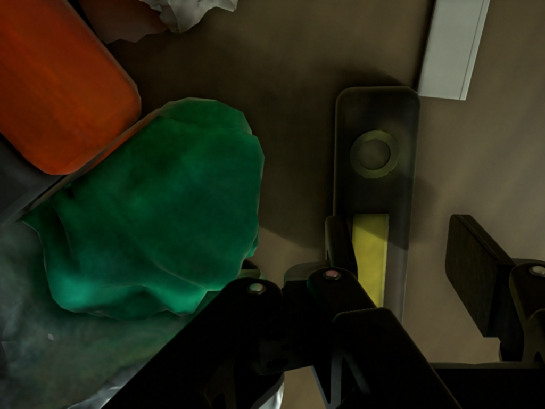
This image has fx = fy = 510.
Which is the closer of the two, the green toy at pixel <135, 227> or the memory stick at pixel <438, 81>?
the green toy
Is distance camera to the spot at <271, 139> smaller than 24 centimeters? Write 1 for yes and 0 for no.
1
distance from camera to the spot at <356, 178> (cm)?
16 centimeters
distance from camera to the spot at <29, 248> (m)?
0.16 meters
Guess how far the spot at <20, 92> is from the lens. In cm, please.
11 centimeters
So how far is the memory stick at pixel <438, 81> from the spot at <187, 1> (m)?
0.08 meters
